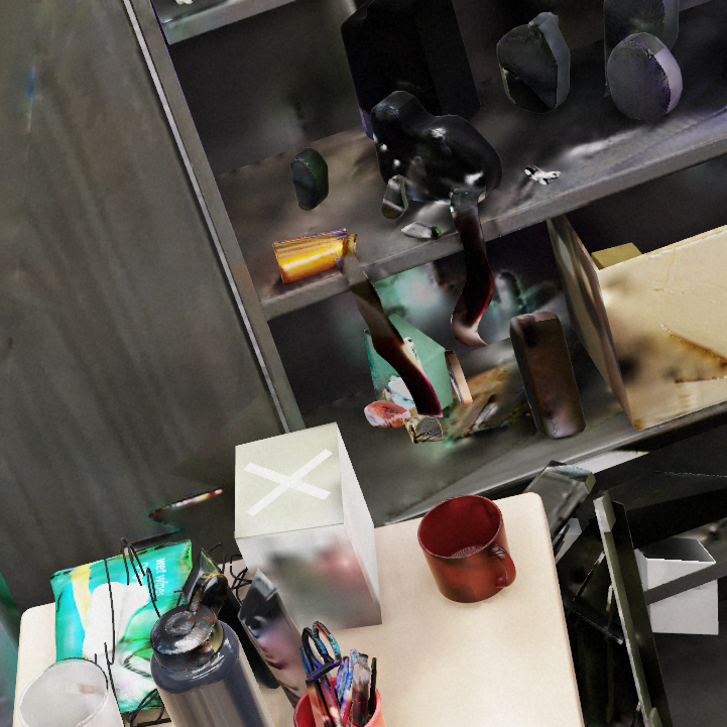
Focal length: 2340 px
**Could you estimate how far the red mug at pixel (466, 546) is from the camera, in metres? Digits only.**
2.52

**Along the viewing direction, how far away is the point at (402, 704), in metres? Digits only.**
2.38

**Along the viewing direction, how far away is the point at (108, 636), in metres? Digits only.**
2.51

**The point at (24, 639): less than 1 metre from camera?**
no

